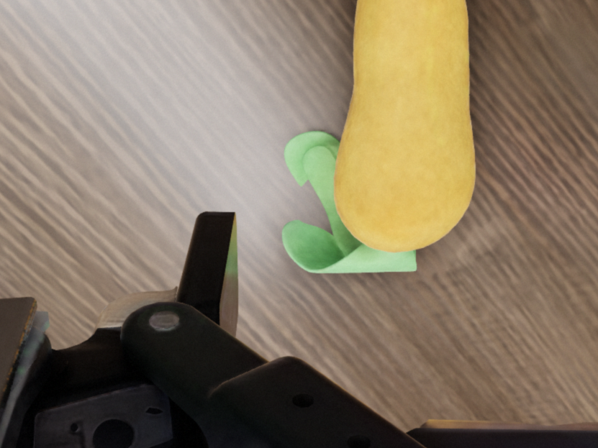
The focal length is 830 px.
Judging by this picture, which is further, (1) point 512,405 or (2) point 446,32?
(1) point 512,405

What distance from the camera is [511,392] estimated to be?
12.00 inches

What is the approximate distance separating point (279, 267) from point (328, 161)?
1.69 inches

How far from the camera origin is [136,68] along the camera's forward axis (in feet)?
0.831

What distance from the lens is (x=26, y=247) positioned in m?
0.280

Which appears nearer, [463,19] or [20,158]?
[463,19]

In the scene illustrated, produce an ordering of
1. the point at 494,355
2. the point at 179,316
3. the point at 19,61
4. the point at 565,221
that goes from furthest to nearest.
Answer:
the point at 494,355, the point at 565,221, the point at 19,61, the point at 179,316

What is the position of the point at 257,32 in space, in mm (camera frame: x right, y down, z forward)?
(-13, -58, 248)

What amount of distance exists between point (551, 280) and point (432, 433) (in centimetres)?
20.1

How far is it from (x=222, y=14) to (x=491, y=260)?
0.121 meters

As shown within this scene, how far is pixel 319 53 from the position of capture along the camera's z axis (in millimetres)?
251

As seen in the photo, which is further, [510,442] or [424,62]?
[424,62]

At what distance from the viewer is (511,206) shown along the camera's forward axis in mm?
273

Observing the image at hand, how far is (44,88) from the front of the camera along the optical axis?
25.6 cm

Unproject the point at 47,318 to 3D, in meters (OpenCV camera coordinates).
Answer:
(-0.035, 0.013, 0.114)

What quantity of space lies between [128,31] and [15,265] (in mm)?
92

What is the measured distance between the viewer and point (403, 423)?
311mm

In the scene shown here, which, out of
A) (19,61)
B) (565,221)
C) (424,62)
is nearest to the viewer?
(424,62)

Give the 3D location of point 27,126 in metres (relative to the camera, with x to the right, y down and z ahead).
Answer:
(-0.086, -0.031, 0.261)

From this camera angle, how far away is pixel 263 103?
258 mm

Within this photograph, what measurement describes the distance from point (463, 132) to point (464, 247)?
0.060 metres

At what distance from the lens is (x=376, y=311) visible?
290mm
